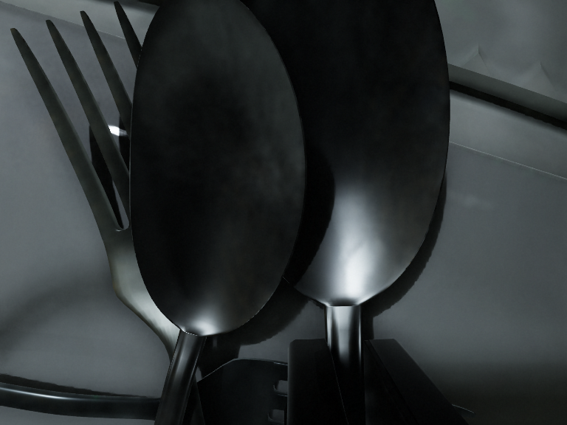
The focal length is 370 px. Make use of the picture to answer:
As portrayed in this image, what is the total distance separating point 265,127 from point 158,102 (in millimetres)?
19

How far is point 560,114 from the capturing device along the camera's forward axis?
118 millimetres

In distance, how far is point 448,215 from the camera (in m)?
0.09

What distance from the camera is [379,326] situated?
8.8 centimetres

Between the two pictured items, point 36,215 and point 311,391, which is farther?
point 36,215

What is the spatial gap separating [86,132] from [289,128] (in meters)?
0.05

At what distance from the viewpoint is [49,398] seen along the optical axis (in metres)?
0.07

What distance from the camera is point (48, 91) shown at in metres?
0.07

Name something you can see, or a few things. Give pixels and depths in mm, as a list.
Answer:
- spoon [231, 144]: 70 mm

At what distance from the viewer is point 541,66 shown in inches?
4.35

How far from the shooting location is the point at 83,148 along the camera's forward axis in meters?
0.08

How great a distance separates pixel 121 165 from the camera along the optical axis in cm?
8.0

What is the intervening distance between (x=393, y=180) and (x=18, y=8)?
101 mm

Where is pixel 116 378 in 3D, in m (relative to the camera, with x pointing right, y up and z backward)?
(-0.040, -0.040, -0.088)

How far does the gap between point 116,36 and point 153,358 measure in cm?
8.1

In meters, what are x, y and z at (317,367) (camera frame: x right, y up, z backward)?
(0.006, -0.025, -0.061)

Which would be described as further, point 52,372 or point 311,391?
point 52,372
